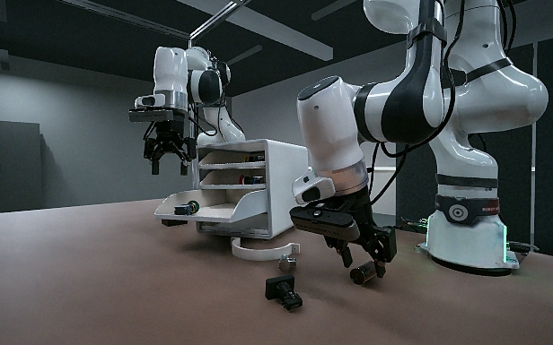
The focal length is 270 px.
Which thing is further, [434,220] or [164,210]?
[164,210]

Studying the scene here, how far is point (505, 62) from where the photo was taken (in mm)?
535

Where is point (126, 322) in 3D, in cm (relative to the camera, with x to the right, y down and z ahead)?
(-22.0, 22.0, 40.2)

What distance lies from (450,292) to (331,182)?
29.9cm

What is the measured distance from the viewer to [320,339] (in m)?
0.36

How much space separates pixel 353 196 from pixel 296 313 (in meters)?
0.20

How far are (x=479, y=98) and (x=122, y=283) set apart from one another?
0.79 m

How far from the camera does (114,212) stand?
1.33 metres

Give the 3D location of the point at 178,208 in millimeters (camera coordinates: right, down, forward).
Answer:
(-264, 96, 736)

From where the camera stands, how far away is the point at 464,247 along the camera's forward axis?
1.885ft

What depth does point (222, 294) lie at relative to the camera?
0.48 metres

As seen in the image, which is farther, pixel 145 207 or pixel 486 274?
pixel 145 207

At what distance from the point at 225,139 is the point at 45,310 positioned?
3.186 ft

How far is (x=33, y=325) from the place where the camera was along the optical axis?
39.5 cm

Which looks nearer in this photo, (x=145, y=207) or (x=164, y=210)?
(x=164, y=210)

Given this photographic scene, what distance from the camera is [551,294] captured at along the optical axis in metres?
0.47

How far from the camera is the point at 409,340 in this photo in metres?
0.35

